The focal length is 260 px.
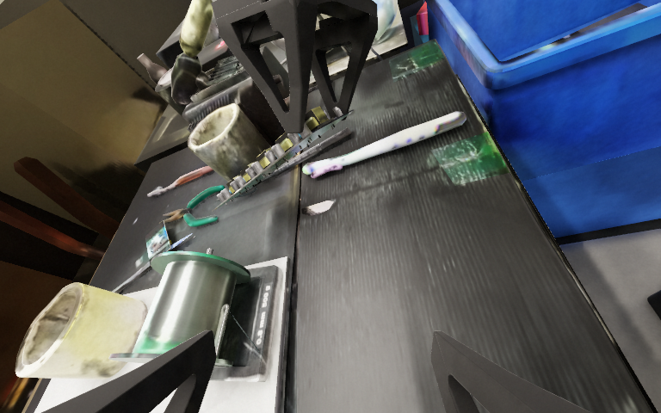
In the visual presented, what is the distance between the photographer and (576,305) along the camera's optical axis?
0.598 feet

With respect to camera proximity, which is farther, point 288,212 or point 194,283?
point 288,212

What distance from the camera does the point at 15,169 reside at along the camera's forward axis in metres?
0.607

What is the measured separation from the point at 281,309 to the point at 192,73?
35.7 centimetres

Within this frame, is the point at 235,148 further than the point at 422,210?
Yes

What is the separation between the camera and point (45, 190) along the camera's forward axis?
638mm

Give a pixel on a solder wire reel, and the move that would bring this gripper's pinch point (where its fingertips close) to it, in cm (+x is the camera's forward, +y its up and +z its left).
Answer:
(253, 299), offset (16.9, -4.3, 7.7)

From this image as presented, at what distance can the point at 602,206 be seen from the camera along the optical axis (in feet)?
2.375

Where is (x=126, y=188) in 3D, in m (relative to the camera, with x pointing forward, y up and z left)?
(0.760, 0.053, 0.591)

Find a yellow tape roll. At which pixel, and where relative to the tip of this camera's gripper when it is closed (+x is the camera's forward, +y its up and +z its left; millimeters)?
(77, 351), offset (166, -94, 256)

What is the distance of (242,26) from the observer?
0.538ft

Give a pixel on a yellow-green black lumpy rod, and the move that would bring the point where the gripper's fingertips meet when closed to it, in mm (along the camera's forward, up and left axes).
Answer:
[190, 42], offset (255, 278, 188)

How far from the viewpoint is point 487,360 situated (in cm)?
7.6

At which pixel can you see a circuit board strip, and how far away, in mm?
(320,118), 204 mm

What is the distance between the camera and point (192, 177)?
48.8cm

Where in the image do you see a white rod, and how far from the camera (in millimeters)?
(379, 147), 323 millimeters

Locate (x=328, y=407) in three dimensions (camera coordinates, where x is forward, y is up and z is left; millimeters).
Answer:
(210, -161, 2)

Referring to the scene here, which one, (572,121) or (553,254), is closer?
(553,254)

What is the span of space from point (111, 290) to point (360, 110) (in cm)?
48.1

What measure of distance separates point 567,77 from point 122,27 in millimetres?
1097

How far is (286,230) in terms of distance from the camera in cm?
33.1

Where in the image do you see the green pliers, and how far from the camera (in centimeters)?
(179, 212), 44.1 centimeters

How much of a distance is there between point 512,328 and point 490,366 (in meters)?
0.152
